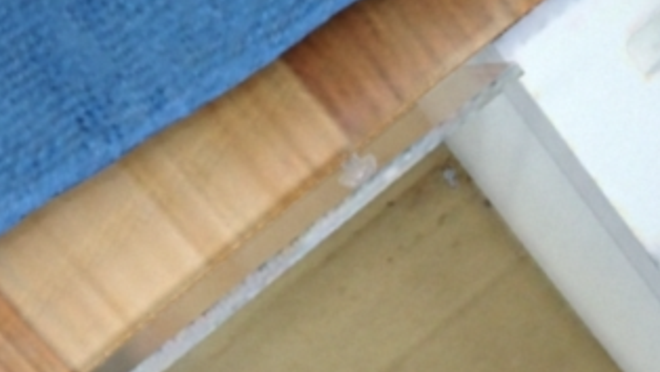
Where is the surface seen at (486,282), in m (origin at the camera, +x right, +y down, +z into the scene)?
(0.046, 0.029, 0.247)

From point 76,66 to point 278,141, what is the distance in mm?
33

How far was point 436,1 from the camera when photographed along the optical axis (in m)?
0.13

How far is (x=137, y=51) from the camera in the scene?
0.12 m

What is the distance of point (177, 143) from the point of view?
0.425 ft

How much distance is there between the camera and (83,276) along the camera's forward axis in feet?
0.43

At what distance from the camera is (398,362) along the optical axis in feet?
0.81

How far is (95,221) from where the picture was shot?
130 mm

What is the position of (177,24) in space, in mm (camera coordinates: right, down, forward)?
(-23, -23, 121)

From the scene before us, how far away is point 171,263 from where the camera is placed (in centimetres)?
13.2

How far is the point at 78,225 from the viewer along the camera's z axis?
12.9cm

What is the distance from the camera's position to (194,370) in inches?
9.46

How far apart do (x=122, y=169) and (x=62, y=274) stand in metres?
0.02

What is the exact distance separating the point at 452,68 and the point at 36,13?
64 millimetres

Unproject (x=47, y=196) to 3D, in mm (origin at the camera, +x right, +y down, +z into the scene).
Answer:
(-44, 1, 122)
